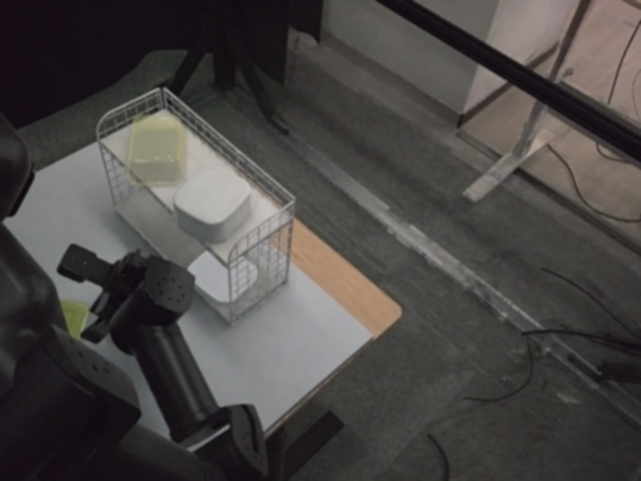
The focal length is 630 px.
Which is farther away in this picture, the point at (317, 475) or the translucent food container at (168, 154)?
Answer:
The point at (317, 475).
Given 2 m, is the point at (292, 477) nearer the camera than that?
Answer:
Yes.
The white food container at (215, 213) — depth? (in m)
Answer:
1.06 m.
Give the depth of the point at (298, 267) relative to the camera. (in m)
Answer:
1.35 m.
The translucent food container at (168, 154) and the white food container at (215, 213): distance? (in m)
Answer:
0.17 m.
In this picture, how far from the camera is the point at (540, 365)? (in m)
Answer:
1.95 m.
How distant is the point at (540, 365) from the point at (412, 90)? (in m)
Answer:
1.28 m.
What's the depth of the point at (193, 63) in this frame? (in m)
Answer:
2.39 m.
